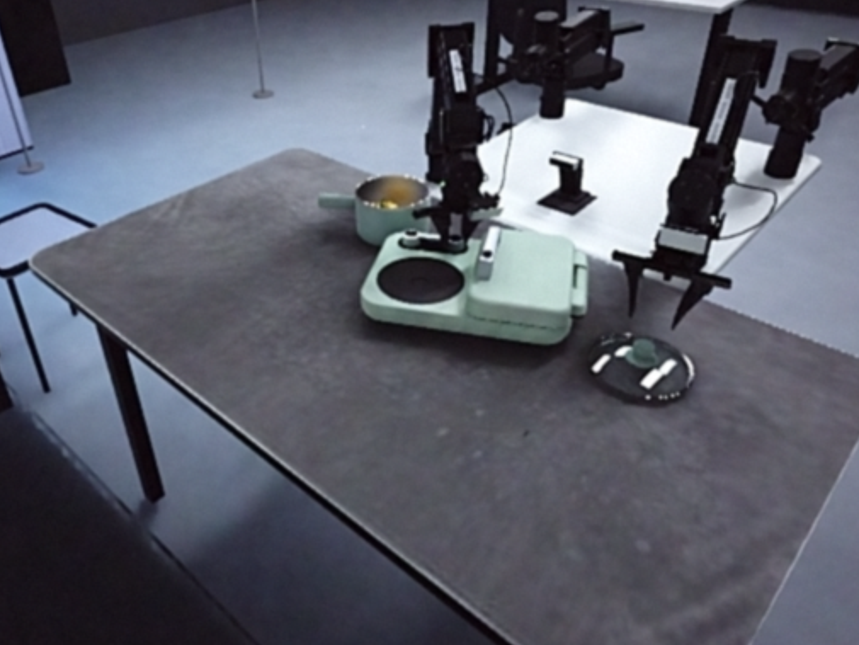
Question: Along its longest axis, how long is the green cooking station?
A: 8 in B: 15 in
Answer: B

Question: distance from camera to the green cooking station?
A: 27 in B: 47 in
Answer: B

